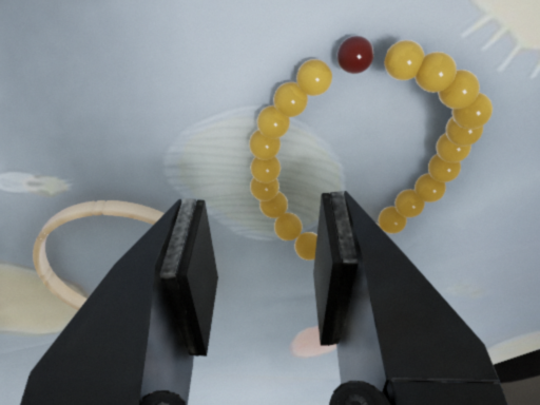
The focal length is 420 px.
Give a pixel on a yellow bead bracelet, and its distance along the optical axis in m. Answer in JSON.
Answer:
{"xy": [398, 61], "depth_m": 0.087}

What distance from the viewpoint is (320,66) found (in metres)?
0.094

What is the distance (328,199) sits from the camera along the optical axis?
3.57 inches

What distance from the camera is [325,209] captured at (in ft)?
0.290

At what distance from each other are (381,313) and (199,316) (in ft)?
0.121

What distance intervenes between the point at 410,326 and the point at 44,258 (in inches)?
4.91

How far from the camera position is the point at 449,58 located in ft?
0.282

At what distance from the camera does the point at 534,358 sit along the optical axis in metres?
0.530

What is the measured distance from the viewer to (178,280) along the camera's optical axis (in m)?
0.073

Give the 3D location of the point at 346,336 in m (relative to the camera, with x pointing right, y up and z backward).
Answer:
(0.016, -0.027, -0.086)

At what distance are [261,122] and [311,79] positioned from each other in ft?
0.054

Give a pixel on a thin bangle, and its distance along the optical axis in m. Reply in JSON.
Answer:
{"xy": [89, 206], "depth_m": 0.124}

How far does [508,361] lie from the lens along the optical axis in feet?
1.755

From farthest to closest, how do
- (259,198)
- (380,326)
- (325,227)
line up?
(259,198) → (325,227) → (380,326)

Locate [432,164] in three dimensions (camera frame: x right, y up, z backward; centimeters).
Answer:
(4.3, 1.0, -11.2)

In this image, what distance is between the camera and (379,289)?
0.067 meters

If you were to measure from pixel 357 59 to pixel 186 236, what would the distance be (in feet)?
0.171

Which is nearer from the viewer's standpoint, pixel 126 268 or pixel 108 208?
pixel 126 268

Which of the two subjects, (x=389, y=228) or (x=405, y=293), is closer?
(x=405, y=293)
